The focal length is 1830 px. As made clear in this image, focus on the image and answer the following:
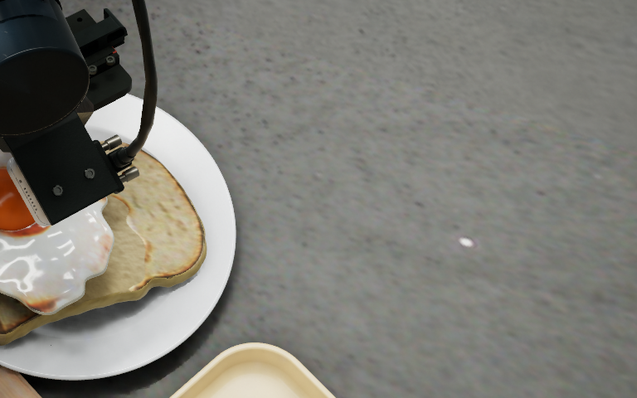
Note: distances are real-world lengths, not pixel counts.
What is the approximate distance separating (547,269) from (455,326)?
7.6 centimetres

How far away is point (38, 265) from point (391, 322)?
0.236 meters

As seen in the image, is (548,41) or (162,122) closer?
(162,122)

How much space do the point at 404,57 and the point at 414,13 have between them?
3.7cm

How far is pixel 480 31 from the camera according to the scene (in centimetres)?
127.0

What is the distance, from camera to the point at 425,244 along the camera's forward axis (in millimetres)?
1194

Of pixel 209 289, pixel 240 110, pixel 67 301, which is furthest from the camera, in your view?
pixel 240 110

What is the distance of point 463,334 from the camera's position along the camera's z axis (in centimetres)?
117.0

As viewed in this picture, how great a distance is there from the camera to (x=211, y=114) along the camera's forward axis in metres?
1.212

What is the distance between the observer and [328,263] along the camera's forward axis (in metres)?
1.177

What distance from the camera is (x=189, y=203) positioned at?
3.776 feet

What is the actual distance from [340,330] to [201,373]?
3.88 inches

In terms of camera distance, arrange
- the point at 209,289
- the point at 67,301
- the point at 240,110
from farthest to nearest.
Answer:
the point at 240,110 → the point at 209,289 → the point at 67,301

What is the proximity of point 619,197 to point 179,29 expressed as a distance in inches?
12.48

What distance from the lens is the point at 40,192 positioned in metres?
0.969

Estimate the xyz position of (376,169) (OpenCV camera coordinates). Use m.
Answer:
(0.039, -0.019, 1.212)

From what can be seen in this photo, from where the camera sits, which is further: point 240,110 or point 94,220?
point 240,110

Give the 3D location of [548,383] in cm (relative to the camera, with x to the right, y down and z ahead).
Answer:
(14.6, 11.7, 116.4)

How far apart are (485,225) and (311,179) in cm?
11.9

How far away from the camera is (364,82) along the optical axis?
48.78 inches

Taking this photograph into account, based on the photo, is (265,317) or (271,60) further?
(271,60)

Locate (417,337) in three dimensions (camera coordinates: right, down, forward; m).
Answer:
(0.063, 0.088, 1.164)

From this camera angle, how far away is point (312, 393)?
1.126 metres
